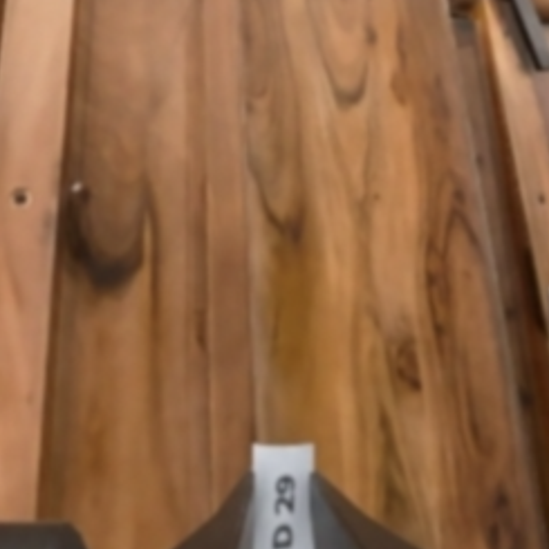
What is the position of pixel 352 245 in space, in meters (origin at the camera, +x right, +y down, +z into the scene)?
(0.051, -0.030, 0.225)

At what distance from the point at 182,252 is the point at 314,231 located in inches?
3.35

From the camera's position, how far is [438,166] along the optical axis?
231 mm

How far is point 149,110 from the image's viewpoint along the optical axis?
20.0 centimetres

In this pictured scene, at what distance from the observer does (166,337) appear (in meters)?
0.21

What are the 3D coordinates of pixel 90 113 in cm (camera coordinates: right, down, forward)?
(-12.0, -11.2, 19.5)

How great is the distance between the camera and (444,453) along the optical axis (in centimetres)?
24.0

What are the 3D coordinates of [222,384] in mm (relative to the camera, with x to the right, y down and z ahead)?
(-26, 44, 186)

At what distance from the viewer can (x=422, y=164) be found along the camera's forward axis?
0.752 ft

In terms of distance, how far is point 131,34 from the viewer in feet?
0.64

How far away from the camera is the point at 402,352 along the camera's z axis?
0.765 feet

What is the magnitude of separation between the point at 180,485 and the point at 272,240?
142mm

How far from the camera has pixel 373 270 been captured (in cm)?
22.8

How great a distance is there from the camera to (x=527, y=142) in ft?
0.88
